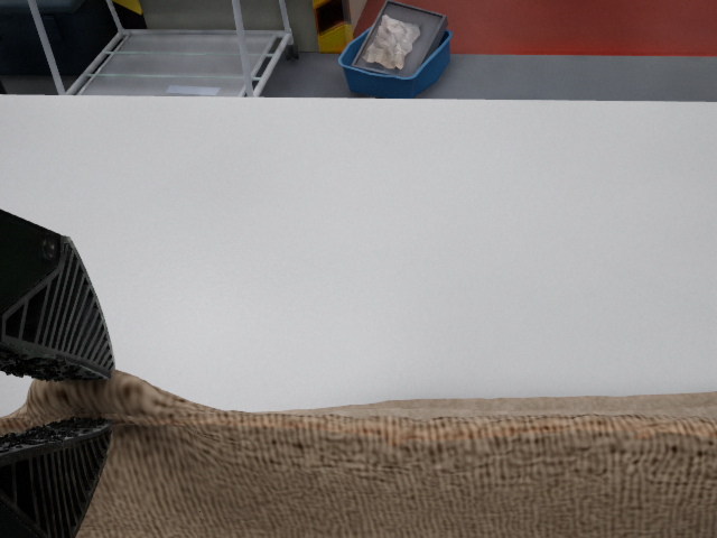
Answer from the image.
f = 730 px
How far is the paper @ (388, 38) beyond the point at (532, 185) as seen from the camera? Answer in millimeters. Number only. 1585
Compare the depth of the point at (12, 145) and the blue bin @ (436, 68). Which is farther? blue bin @ (436, 68)
The point at (436, 72) and the point at (651, 379): which is further from the camera? point at (436, 72)
Checking: how far is the rack @ (141, 72) from my camera right now? Answer in millimeters. Number only. 2031
Distance of the point at (706, 219) from the lens? Answer in millimeters. Number only. 374
